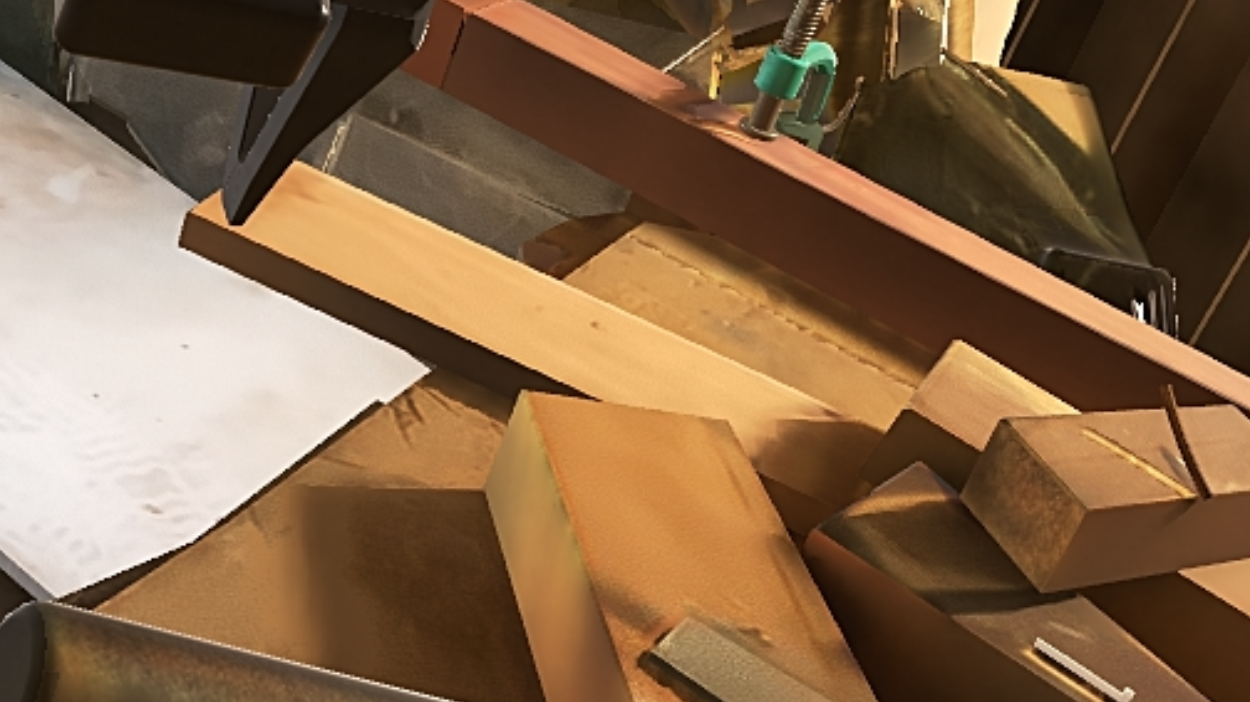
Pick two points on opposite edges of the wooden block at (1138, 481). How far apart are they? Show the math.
Actual size: about 5.6 cm
Edges: (1126, 411), (1154, 575)
Size in the image = sqrt((1154 - 1126)^2 + (575 - 411)^2) = 166 px
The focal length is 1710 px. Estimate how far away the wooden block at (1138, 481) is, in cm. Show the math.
Distance from the camera = focal length * actual size / size in the image = 1710 * 5.6 / 166 = 57.7 cm
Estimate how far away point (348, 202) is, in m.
0.692
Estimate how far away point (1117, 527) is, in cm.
54.1
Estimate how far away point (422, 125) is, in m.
1.883
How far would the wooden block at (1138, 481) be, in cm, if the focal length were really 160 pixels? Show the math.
Distance from the camera = focal length * actual size / size in the image = 160 * 5.6 / 166 = 5.4 cm
